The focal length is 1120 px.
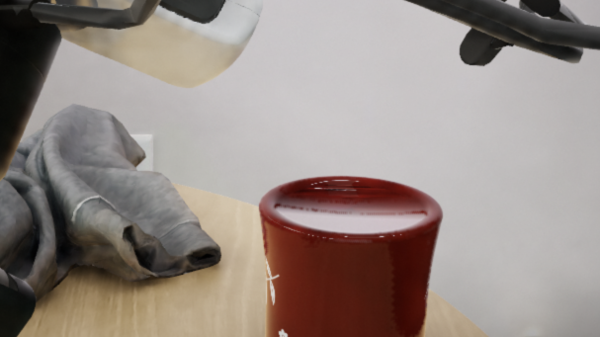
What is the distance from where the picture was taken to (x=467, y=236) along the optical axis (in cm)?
192.5

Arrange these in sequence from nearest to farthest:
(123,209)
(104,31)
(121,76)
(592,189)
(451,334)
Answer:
(104,31) → (451,334) → (123,209) → (121,76) → (592,189)

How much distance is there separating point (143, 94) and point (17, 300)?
1554 mm

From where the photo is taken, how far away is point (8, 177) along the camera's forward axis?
68.1cm

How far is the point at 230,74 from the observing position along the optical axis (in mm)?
1811

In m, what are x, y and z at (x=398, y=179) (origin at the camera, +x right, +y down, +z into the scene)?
(0.166, 0.018, 1.885)

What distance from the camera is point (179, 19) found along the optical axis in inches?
12.26

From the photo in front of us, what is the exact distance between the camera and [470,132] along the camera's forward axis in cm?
186.9

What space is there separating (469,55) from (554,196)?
5.685 ft

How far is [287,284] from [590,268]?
4.948ft

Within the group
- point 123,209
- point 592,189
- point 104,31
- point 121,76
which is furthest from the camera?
point 592,189

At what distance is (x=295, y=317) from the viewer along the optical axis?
0.55 metres

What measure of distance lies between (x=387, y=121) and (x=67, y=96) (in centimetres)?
52.1

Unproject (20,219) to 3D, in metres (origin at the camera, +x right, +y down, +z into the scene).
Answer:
(-0.160, 0.029, 0.645)

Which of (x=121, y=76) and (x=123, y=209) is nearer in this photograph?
(x=123, y=209)

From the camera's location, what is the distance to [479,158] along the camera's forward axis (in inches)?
74.17

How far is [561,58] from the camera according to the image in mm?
232

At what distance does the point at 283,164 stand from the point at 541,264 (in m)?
0.49

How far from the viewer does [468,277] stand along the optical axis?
194.8 centimetres

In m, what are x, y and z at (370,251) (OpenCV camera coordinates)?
(0.033, 0.039, 0.523)

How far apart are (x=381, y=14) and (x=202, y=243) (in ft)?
3.75

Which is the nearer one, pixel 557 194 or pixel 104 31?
pixel 104 31

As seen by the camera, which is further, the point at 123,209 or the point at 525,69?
the point at 525,69
